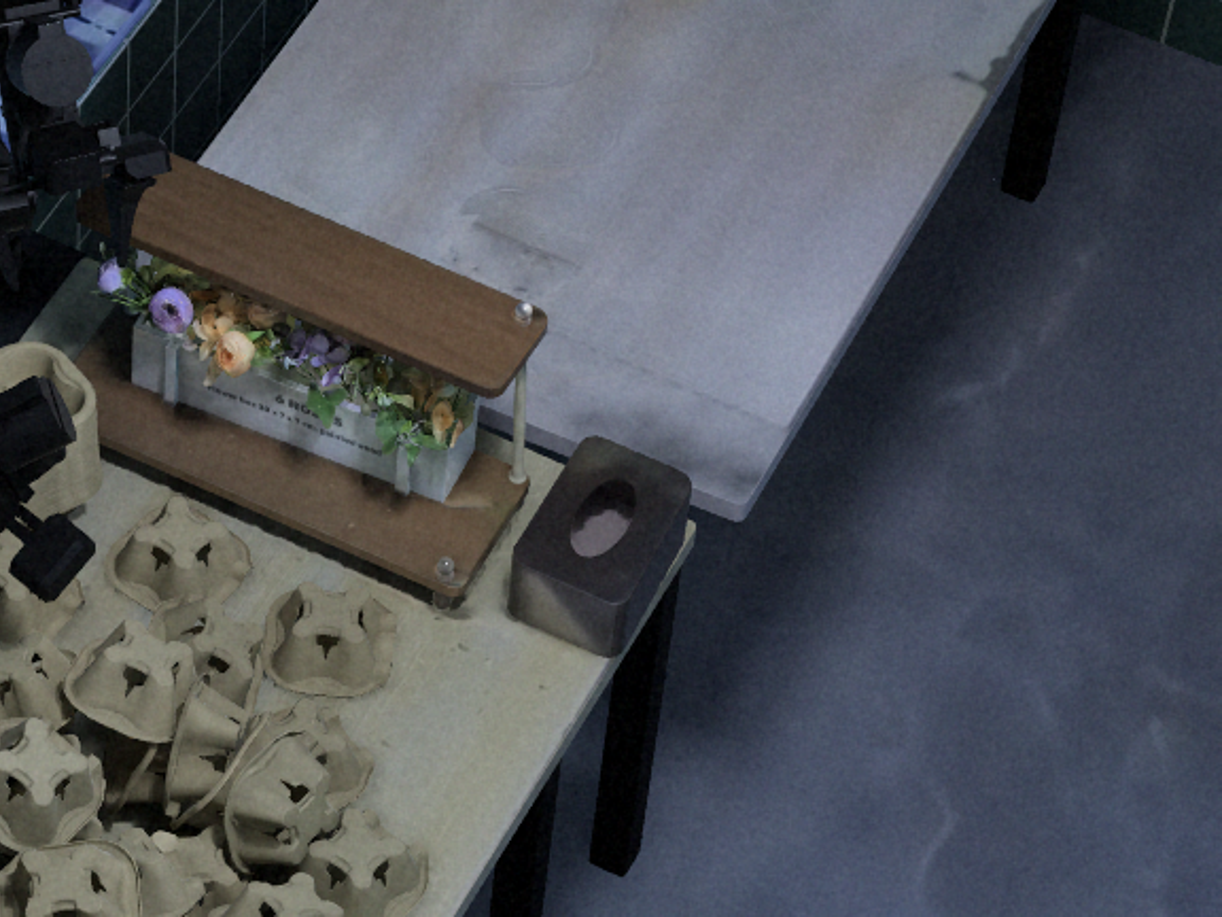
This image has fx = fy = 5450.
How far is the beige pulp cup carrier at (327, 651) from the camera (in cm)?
455.0
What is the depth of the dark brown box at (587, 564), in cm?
467.1
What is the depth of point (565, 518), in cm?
455.4
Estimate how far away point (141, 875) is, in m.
4.332
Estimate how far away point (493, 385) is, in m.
4.419
